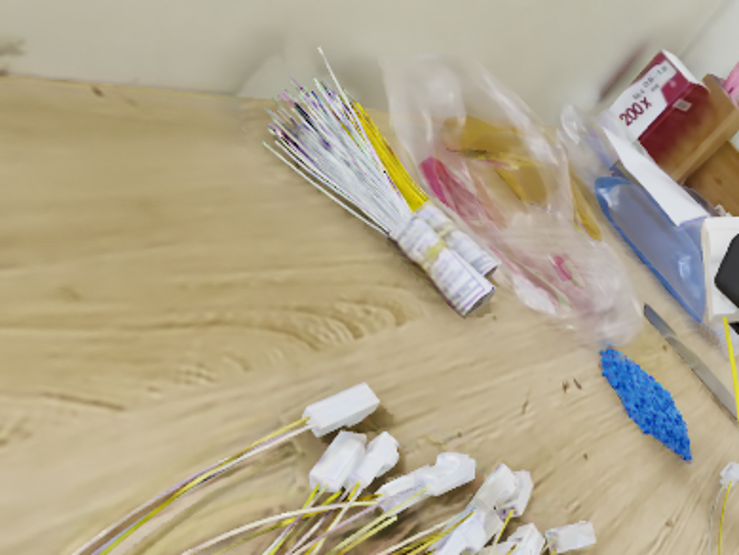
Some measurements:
how far is point (29, 151) from the red box located at (644, 114) in real life
I need it in cm. Roughly is fine.
Around 53 cm.
how far away is the red box located at (644, 114) from the camera in this shot
I need it in cm. Roughly is fine.
Close to 72 cm.
How far does point (29, 151) lie from the point of view of this shot, in cm? Roughly is fine.
It's about 36 cm away.
Which one is more distant from the lens: point (329, 369) or point (152, 388)?
That's point (329, 369).
Estimate the camera's range to point (344, 238). I need it in cm. Roughly is fine.
Its depth is about 42 cm.
Find the distance between point (318, 173) and the camera. I need it in cm. Roughly is fine.
Looks like 45 cm.
